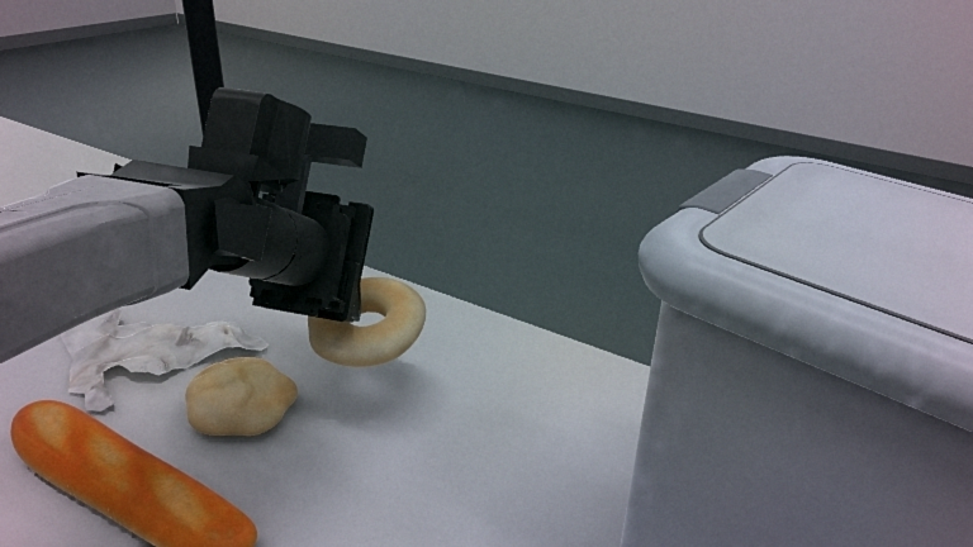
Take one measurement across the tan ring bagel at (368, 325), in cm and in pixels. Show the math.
Actual size ≈ 10.5 cm
Edge pixels: (323, 358), (416, 291)
Size in the image = √((416 − 323)² + (358 − 291)²) = 115 px
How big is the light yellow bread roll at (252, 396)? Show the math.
Actual size ≈ 10.4 cm
Edge pixels: (184, 396), (297, 396)
Size in the image = 297 − 184 = 113 px
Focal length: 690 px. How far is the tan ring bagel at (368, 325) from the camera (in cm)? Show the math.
Distance from the camera = focal length × actual size / size in the image = 690 × 10.5 / 115 = 63.0 cm
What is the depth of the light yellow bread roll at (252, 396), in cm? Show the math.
Distance from the camera = focal length × actual size / size in the image = 690 × 10.4 / 113 = 63.5 cm
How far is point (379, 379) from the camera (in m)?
0.736
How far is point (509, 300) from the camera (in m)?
2.321
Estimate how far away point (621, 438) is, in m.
0.676
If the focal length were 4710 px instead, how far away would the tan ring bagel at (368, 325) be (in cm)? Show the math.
Distance from the camera = focal length × actual size / size in the image = 4710 × 10.5 / 115 = 430.0 cm
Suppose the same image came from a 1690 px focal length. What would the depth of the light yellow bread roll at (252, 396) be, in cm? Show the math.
Distance from the camera = focal length × actual size / size in the image = 1690 × 10.4 / 113 = 155.5 cm
